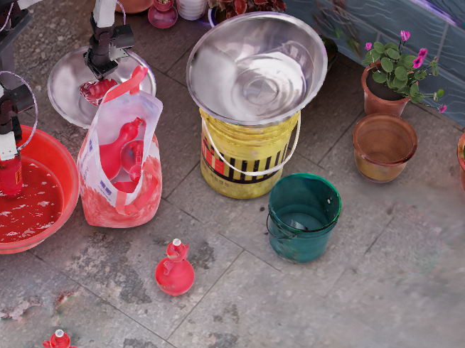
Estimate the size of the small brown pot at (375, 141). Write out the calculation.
Real size ≈ 21.4 cm
Edges: (360, 173), (401, 117)
Size in pixels = √((401 − 360)² + (173 − 117)²) = 69 px
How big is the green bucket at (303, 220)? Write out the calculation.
Real size ≈ 27.4 cm
Edges: (289, 261), (313, 174)
Size in pixels = √((313 − 289)² + (261 − 174)²) = 90 px
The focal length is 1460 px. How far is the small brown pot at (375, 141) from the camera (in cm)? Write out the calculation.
Distance from the camera = focal length × real size ÷ size in pixels = 1460 × 21.4 ÷ 69 = 452.8 cm
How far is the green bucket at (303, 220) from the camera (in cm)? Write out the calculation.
Distance from the camera = focal length × real size ÷ size in pixels = 1460 × 27.4 ÷ 90 = 444.5 cm
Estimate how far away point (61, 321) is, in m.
4.286
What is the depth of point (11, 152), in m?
4.224
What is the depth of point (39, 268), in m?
4.385
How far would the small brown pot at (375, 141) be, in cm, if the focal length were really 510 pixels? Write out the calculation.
Distance from the camera = focal length × real size ÷ size in pixels = 510 × 21.4 ÷ 69 = 158.2 cm
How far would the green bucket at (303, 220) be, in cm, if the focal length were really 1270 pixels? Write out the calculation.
Distance from the camera = focal length × real size ÷ size in pixels = 1270 × 27.4 ÷ 90 = 386.6 cm
